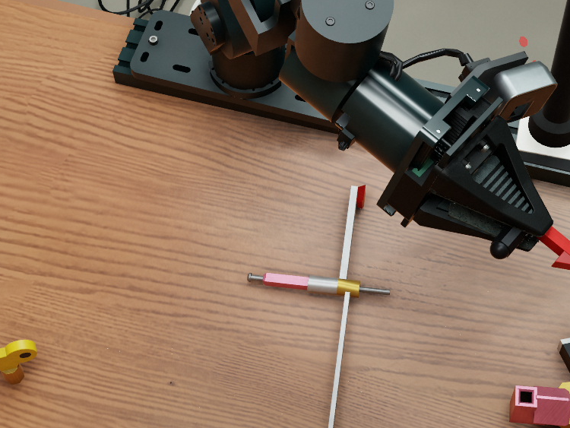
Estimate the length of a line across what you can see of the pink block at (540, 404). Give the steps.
Physical size ≈ 2.9 cm
Opposite edges: (539, 424), (542, 386)
Size in pixels = √((542 - 539)² + (424 - 386)²) = 38 px
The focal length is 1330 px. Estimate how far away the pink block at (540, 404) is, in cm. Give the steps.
Distance = focal length · physical size / size in pixels = 1330 · 2.9 / 38 = 101.5 cm
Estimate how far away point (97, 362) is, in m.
1.051
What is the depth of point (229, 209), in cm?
111.0
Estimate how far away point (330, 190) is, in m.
1.112
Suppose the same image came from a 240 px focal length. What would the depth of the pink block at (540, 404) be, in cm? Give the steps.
Distance = focal length · physical size / size in pixels = 240 · 2.9 / 38 = 18.3 cm
